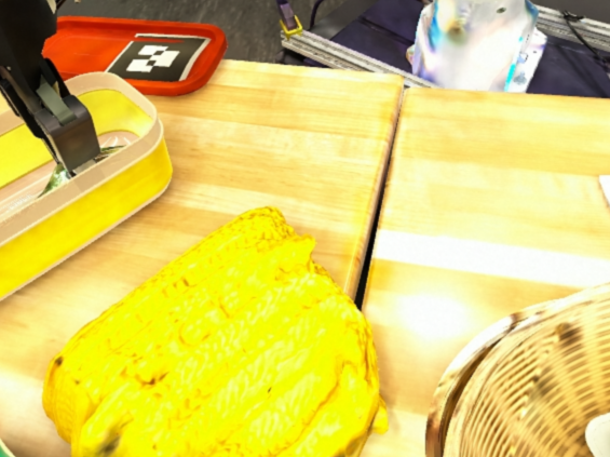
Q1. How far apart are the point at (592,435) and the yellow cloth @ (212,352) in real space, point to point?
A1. roughly 19.8 centimeters

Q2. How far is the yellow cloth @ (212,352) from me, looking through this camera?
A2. Maybe 29.2 centimeters.

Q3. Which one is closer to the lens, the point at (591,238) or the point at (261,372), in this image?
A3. Going with the point at (261,372).

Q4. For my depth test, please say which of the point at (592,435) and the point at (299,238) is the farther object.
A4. It would be the point at (299,238).

